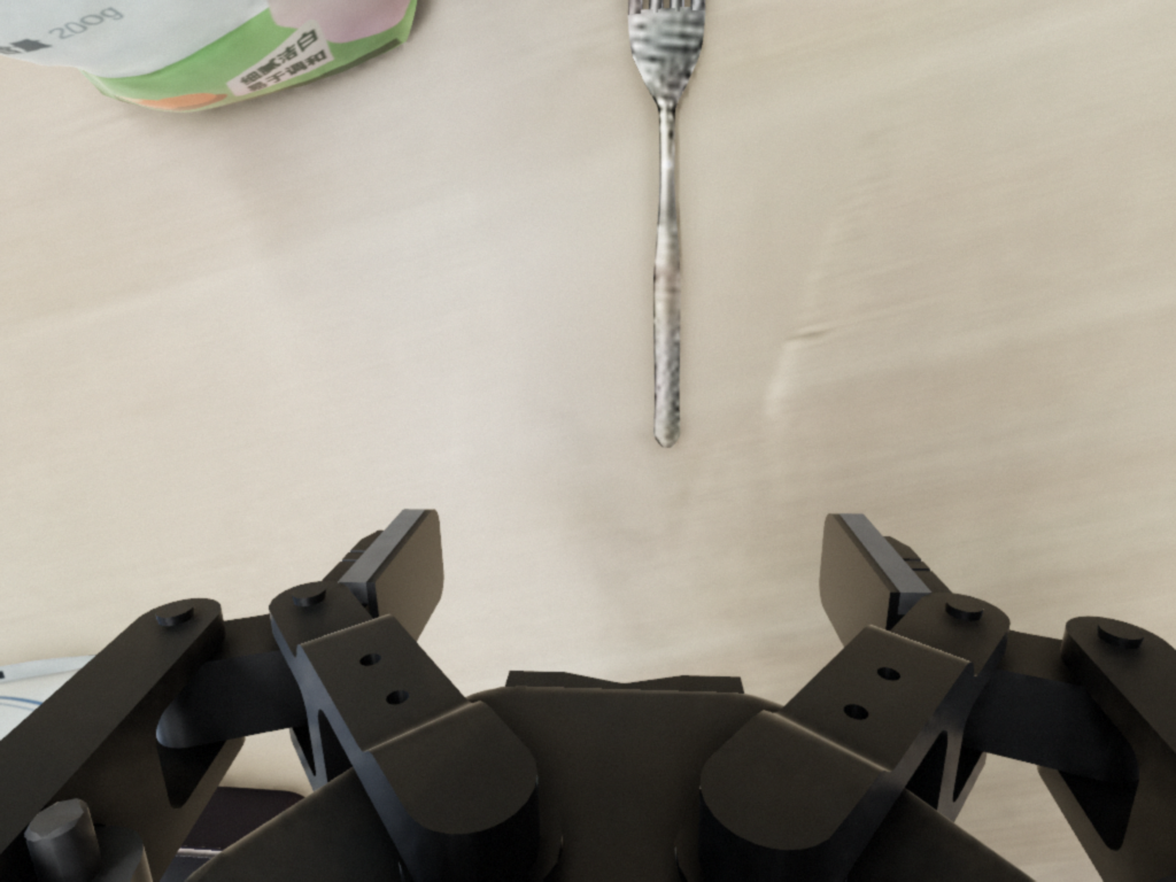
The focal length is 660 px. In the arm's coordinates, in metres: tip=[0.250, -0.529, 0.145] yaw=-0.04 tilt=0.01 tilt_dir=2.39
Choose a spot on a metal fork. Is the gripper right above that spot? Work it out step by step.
Metal fork: at (660, 70)
Going straight down, the gripper lands at: (632, 435)
Offset right in the image: about 0.009 m
Offset up in the image: about 0.119 m
Image right, in the arm's axes = (cos(yaw), sin(yaw)) = (cos(-0.04), sin(-0.04)) = (0.999, -0.040)
Image up, in the arm's axes = (-sin(yaw), cos(yaw)) = (0.040, 0.999)
Move = offset right * image right + offset up * image up = 0.009 * (0.999, -0.040) + 0.119 * (0.040, 0.999) = (0.014, 0.119) m
New position = tip + move = (0.250, -0.529) + (0.014, 0.119) = (0.264, -0.410) m
Length of the move = sqrt(0.014^2 + 0.119^2) = 0.120 m
Lined up (within 0.02 m)? 0.120 >= 0.02, so no
